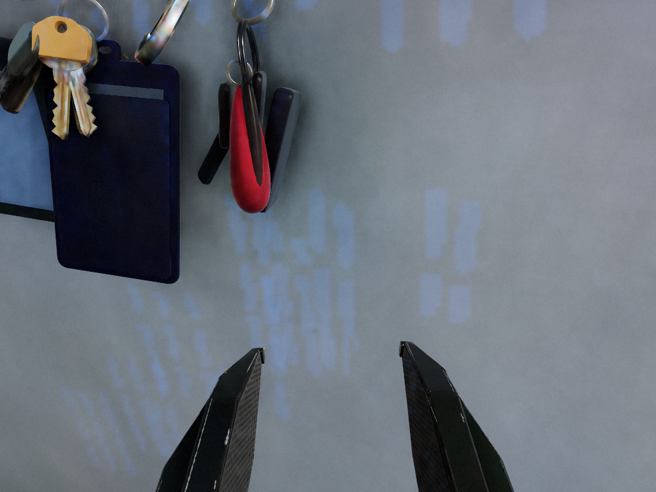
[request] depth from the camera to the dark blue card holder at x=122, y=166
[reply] 19.7 centimetres
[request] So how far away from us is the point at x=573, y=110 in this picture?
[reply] 14.6 centimetres
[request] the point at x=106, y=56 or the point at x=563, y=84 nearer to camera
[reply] the point at x=563, y=84
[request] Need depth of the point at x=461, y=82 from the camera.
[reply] 15.4 centimetres
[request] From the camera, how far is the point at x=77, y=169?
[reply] 20.1 centimetres
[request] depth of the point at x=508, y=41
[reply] 14.3 centimetres
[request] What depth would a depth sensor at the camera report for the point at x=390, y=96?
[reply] 16.6 centimetres
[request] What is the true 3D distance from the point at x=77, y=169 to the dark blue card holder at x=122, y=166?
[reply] 2.6 centimetres
